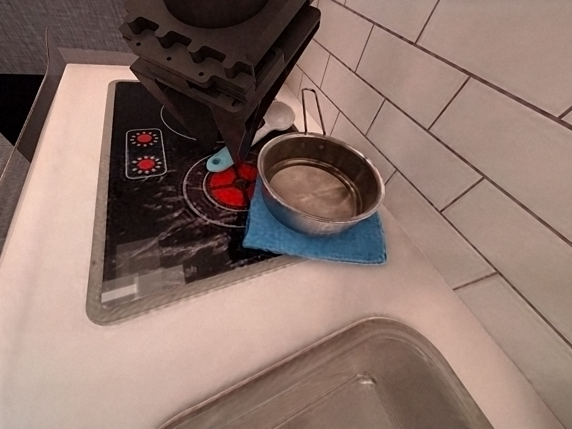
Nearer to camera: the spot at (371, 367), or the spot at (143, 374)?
The spot at (143, 374) is nearer.

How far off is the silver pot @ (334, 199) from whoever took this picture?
I'd estimate 18.3 centimetres.

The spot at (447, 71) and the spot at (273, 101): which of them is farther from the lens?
The spot at (273, 101) lies farther out.

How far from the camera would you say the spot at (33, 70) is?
Roughly 30.4 centimetres from the viewpoint.

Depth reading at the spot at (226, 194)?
17.4 centimetres.

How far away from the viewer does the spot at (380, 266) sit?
That's 16.5 centimetres.

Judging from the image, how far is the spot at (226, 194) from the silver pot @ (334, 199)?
Roughly 9.2 centimetres in a straight line.

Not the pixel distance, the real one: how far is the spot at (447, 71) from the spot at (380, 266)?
Roughly 14.1 centimetres.

